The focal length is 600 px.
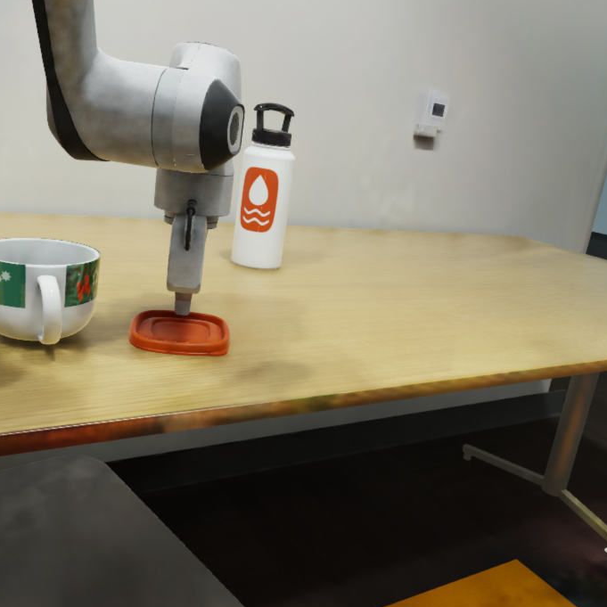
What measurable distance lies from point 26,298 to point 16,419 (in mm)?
146

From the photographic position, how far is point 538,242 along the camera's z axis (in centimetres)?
194.4

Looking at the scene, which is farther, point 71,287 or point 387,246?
point 387,246

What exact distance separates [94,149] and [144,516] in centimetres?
38.6

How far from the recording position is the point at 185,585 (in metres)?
0.258

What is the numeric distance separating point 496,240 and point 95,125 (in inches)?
60.53

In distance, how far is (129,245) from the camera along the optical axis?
42.76 inches

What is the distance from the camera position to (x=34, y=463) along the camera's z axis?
12.82 inches

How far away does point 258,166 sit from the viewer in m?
0.998

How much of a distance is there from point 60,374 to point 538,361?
58.6 cm

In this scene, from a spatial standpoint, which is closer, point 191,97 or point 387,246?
point 191,97

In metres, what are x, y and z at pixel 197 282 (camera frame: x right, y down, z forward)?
(-0.110, -0.021, 0.617)

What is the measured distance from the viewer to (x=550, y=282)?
1.327m

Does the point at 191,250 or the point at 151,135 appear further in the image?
the point at 191,250

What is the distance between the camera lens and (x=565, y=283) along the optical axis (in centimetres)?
133.3

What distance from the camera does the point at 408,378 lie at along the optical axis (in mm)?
666

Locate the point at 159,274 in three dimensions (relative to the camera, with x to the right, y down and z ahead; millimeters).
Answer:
(-226, -46, 930)

